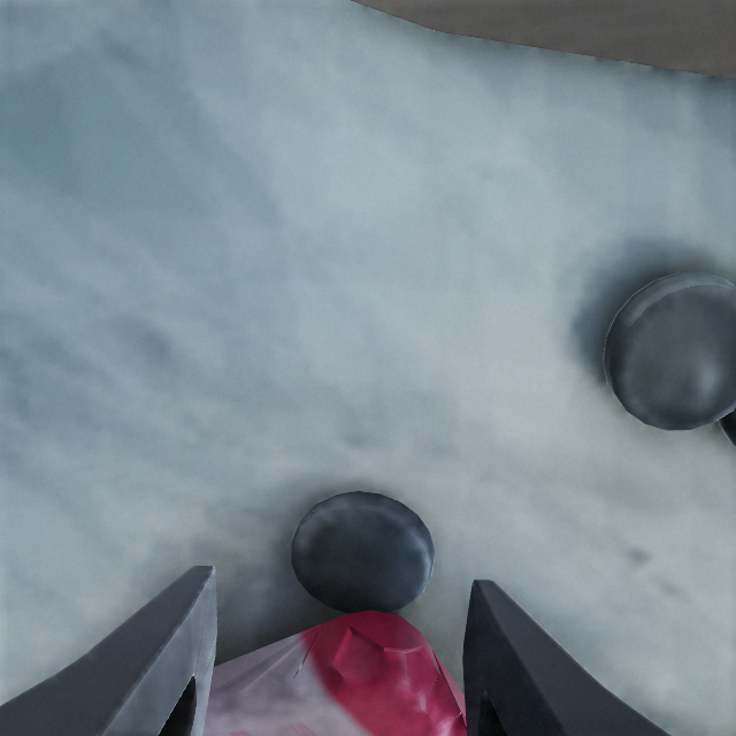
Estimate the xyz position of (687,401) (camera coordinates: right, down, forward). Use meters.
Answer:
(0.044, 0.005, 0.112)

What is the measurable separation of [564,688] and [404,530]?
0.047 m

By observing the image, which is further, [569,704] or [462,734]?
[462,734]

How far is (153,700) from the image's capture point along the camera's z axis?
0.263 feet

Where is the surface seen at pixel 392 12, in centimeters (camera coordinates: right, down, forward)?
(0.3, -3.9, 8.8)

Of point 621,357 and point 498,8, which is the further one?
point 621,357

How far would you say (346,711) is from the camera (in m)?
0.123

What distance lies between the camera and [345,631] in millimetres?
125

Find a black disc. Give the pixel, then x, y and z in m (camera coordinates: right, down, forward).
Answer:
[370,573], at (0.000, 0.031, 0.125)

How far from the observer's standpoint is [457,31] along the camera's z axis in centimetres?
8.9

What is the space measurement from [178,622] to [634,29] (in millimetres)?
82

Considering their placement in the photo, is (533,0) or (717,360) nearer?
(533,0)

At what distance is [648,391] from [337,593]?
56 mm

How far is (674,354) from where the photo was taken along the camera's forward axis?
0.357 ft

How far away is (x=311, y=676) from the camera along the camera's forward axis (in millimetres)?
124

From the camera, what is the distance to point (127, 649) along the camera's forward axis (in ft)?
0.266

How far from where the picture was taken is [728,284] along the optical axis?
106 millimetres
